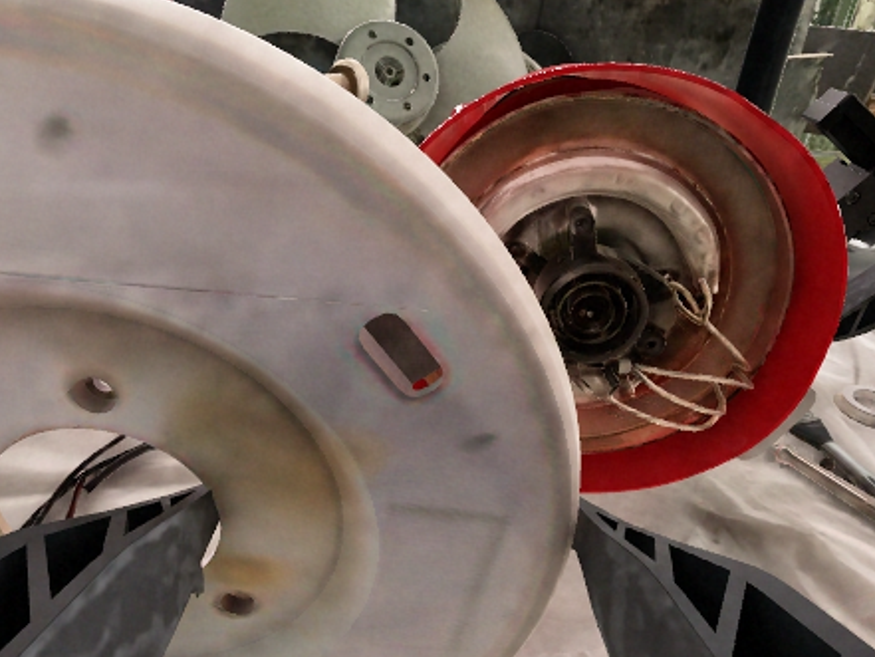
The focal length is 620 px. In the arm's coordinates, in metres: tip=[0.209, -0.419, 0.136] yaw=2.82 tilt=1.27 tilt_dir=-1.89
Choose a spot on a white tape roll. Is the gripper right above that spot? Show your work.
White tape roll: at (856, 413)
Going straight down, the gripper lands: below the picture
Error right in the picture ≈ 0.311 m
Error up in the picture ≈ 0.263 m
Picture right, in the arm's axes = (cos(yaw), sin(yaw)) = (cos(2.82), sin(2.82)) = (-0.949, 0.316)
Picture up, in the arm's axes = (-sin(yaw), cos(yaw)) = (-0.316, -0.949)
Move = error right × picture right + error up × picture up = 0.311 × (-0.949, 0.316) + 0.263 × (-0.316, -0.949) = (-0.378, -0.151) m
Target = tip + move = (0.209, -0.419) + (-0.378, -0.151) = (-0.169, -0.570) m
Distance to move = √((-0.378)² + (-0.151)²) = 0.407 m
Lined up (within 0.02 m)? 0.407 ≥ 0.02, so no
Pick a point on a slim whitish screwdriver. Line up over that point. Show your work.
Slim whitish screwdriver: at (830, 479)
Going straight down, the gripper lands: below the picture
Error right in the picture ≈ 0.249 m
Error up in the picture ≈ 0.188 m
Picture right, in the arm's axes = (cos(yaw), sin(yaw)) = (cos(2.82), sin(2.82)) = (-0.949, 0.316)
Picture up, in the arm's axes = (-sin(yaw), cos(yaw)) = (-0.316, -0.949)
Move = error right × picture right + error up × picture up = 0.249 × (-0.949, 0.316) + 0.188 × (-0.316, -0.949) = (-0.296, -0.100) m
Target = tip + move = (0.209, -0.419) + (-0.296, -0.100) = (-0.087, -0.519) m
Distance to move = √((-0.296)² + (-0.100)²) = 0.312 m
Lined up already (within 0.02 m)? 0.312 ≥ 0.02, so no
